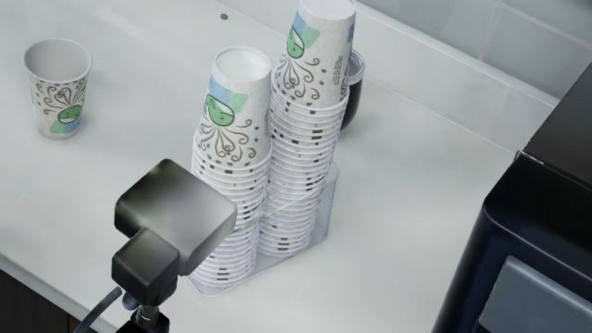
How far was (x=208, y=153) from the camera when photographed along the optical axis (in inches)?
47.12

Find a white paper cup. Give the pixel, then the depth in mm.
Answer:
(49, 61), 1460 mm

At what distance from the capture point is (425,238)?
56.67 inches

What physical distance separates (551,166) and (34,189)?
2.424ft

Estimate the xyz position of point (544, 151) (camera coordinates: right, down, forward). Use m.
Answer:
(0.207, -0.013, 0.918)

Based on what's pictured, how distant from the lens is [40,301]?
1.38m

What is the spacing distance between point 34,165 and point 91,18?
0.32 meters

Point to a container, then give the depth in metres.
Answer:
(218, 278), 1.303 metres

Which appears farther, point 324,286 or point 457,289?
point 324,286

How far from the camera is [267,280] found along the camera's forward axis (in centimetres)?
135.2

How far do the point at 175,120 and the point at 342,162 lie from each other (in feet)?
0.79

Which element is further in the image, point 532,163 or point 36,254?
point 36,254

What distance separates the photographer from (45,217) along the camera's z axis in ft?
4.51

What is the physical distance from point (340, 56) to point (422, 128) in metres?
0.43

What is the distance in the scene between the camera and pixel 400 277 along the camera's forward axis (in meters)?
1.39

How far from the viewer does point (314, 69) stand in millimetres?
1188

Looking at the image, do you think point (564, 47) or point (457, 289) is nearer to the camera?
point (457, 289)

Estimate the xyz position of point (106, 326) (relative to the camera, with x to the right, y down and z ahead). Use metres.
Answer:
(-0.220, 0.187, 1.283)

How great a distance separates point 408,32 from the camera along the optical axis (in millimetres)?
1570
